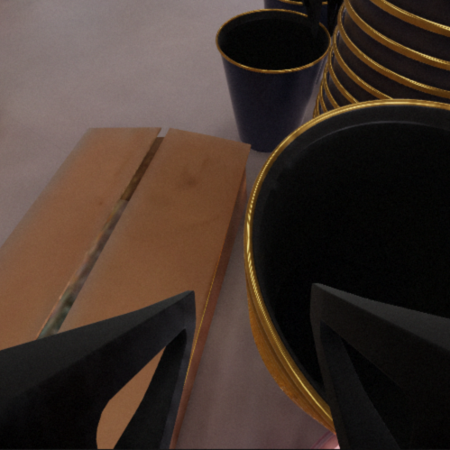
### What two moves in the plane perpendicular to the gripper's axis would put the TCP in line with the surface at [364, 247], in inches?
Right: 6.3 inches, down: 3.4 inches.

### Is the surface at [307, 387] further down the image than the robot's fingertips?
Yes.

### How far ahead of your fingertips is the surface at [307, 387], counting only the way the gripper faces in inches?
0.4 inches.

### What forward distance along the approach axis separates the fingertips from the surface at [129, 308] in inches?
9.8 inches.

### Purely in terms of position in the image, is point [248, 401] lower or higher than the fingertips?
Lower.

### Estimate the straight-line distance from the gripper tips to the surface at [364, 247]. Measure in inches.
13.0 inches.

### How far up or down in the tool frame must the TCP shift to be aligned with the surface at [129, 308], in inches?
Down: 6.5 inches.

